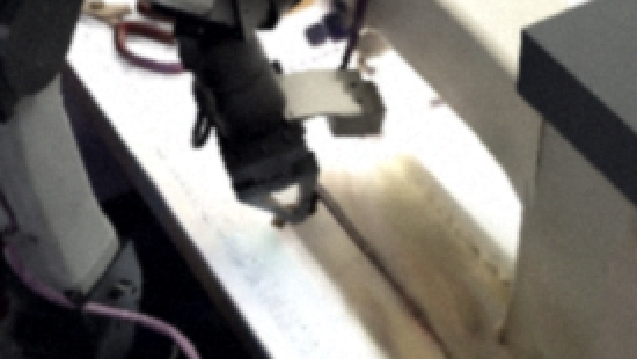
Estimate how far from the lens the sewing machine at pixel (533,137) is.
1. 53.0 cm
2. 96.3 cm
2. 96.3 cm
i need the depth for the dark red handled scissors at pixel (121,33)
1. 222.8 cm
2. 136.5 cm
2. 136.5 cm
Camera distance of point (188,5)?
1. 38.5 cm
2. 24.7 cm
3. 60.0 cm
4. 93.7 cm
4. 93.7 cm
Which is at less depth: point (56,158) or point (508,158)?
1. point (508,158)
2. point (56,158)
2. point (56,158)
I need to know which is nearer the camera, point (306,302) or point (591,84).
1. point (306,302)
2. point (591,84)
2. point (591,84)
